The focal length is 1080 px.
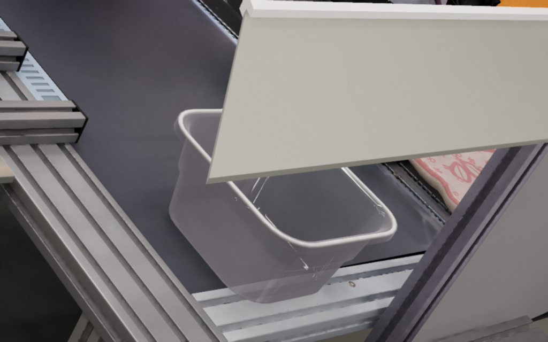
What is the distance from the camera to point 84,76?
3.804 feet

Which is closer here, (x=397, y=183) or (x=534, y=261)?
(x=534, y=261)

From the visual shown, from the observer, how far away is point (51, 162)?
3.279 ft

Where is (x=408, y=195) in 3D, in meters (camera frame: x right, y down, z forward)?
(0.160, 0.029, 1.291)

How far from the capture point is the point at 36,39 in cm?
117.6

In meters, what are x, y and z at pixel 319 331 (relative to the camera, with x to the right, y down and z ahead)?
(0.042, 0.151, 1.018)

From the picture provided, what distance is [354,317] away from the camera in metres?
1.03

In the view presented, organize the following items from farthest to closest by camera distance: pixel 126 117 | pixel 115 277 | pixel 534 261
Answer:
pixel 534 261 → pixel 126 117 → pixel 115 277

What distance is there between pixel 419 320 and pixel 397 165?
1.110ft

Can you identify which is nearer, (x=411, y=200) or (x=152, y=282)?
(x=152, y=282)

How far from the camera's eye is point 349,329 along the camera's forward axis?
1.04 metres

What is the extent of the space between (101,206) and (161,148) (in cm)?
14.9

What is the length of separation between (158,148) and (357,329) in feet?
0.89

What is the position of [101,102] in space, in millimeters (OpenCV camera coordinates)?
(-180, -72, 1131)

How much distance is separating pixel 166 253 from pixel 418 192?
442 mm

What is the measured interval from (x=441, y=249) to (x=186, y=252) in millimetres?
237

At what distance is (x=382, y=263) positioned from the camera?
113.0 centimetres

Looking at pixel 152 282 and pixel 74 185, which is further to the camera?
pixel 74 185

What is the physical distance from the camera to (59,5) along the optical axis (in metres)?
1.27

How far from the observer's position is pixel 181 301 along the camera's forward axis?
0.93m

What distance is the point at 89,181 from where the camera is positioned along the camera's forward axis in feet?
3.33

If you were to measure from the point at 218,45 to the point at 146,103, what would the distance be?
0.799ft

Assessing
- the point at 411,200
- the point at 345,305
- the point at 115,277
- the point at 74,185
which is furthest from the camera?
the point at 411,200
